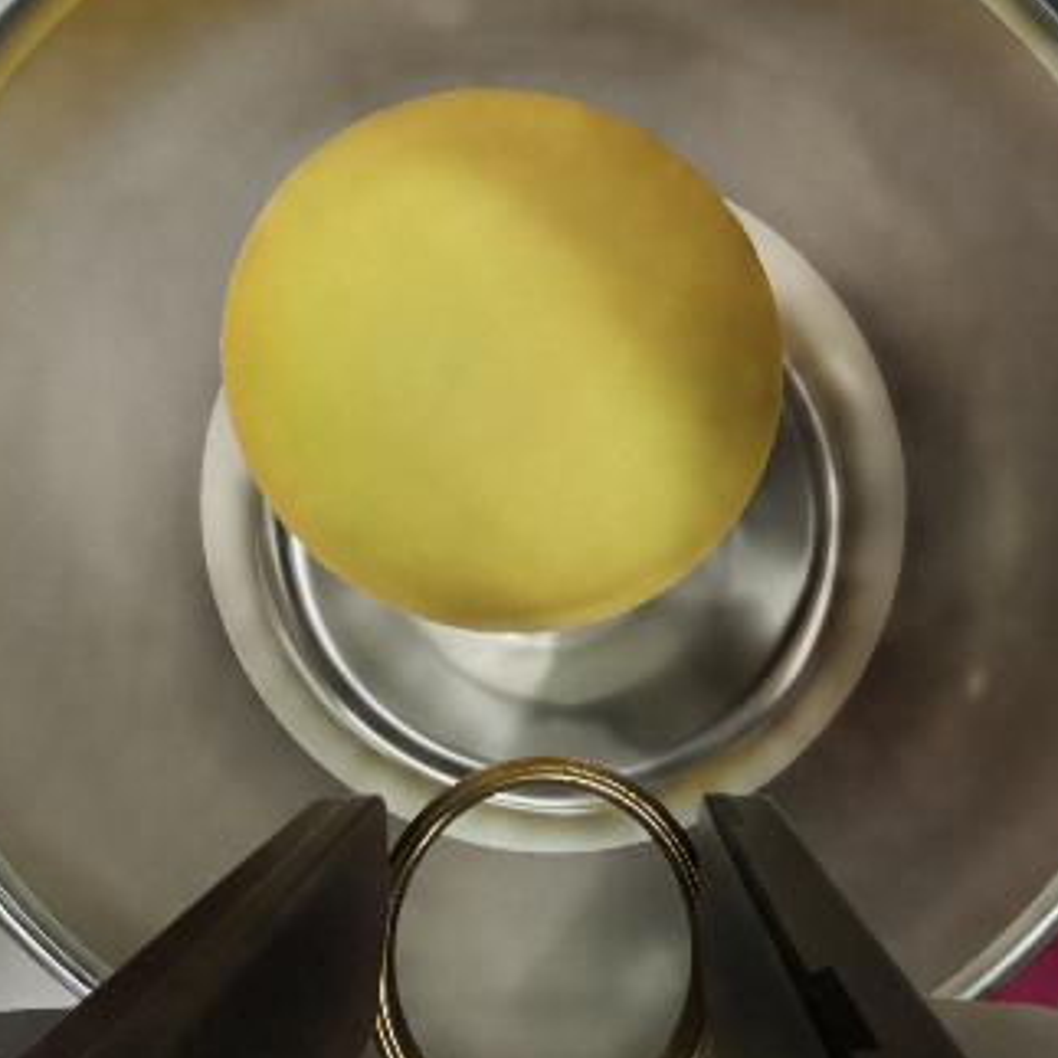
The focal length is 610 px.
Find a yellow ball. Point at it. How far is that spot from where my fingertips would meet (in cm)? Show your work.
Where the fingertips would meet: pixel (542, 902), depth ~ 6.4 cm
Yellow ball: pixel (479, 450), depth ~ 5.1 cm
Forward = object depth - fingertip depth = 5.1 - 6.4 = -1.3 cm
Right of the fingertips ~ -0.4 cm
Down from the fingertips ~ -4.4 cm
Distance = sqrt(forward**2 + right**2 + down**2) = sqrt((-1.3)**2 + (-0.4)**2 + (-4.4)**2) = 4.6 cm
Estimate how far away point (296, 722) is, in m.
0.114
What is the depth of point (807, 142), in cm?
7.1
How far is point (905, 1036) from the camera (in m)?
0.029
